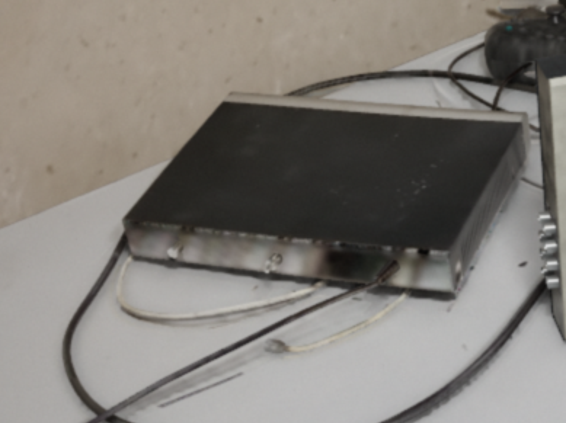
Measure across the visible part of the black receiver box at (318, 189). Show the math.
True span ≈ 27.4 cm
Edge pixels: (157, 178), (503, 203)
Apparent span = √((503 - 157)² + (203 - 178)²) = 347 px
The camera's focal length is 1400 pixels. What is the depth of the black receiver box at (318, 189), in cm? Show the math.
Depth = focal length × true span / apparent span = 1400 × 27.4 / 347 = 110.5 cm
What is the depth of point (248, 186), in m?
1.091
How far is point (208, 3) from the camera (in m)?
1.268
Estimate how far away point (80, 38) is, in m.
1.222
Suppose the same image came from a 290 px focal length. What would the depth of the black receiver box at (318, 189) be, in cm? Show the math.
Depth = focal length × true span / apparent span = 290 × 27.4 / 347 = 22.9 cm
